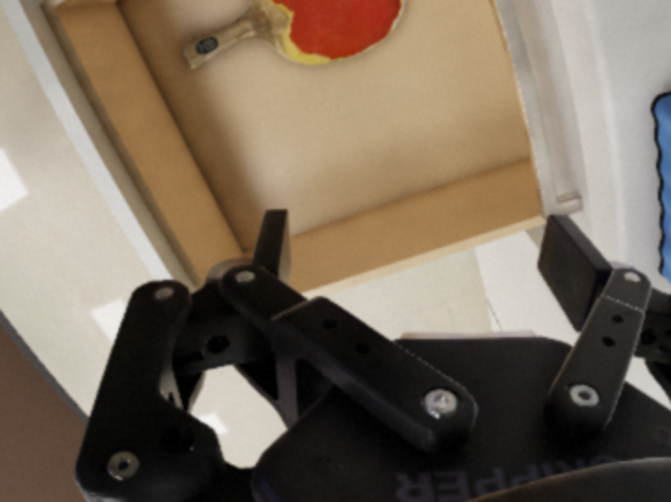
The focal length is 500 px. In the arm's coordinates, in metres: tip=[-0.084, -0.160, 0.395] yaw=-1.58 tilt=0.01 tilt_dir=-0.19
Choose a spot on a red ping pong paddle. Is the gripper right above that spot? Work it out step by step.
Red ping pong paddle: at (316, 6)
Going straight down, the gripper lands at: (351, 61)
Error right in the picture ~ -0.040 m
Error up in the picture ~ 0.066 m
Picture right, in the arm's axes = (cos(yaw), sin(yaw)) = (cos(-1.58), sin(-1.58)) = (-0.009, -1.000)
Picture up, in the arm's axes = (-sin(yaw), cos(yaw)) = (1.000, -0.009)
Move = error right * picture right + error up * picture up = -0.040 * (-0.009, -1.000) + 0.066 * (1.000, -0.009) = (0.066, 0.039) m
Goal = tip + move = (-0.084, -0.160) + (0.066, 0.039) = (-0.018, -0.121) m
Length of the move = sqrt(0.066**2 + 0.039**2) = 0.077 m
Lined up (within 0.02 m)? 0.077 >= 0.02, so no
